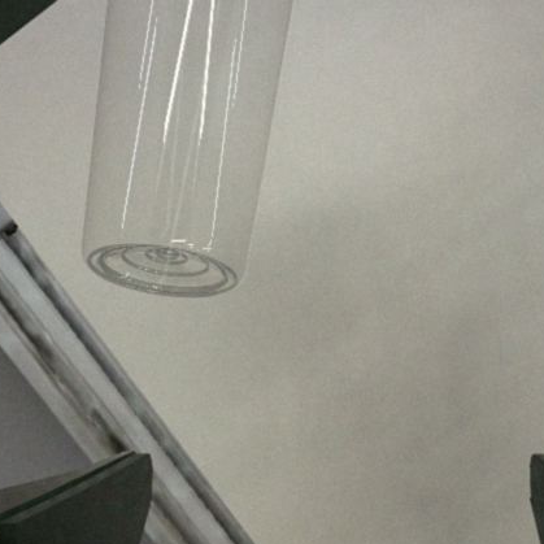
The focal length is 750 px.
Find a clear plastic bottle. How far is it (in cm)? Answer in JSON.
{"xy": [164, 95], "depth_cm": 22.6}
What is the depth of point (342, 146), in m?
0.283
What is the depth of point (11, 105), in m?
0.290
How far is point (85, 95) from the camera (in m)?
0.286
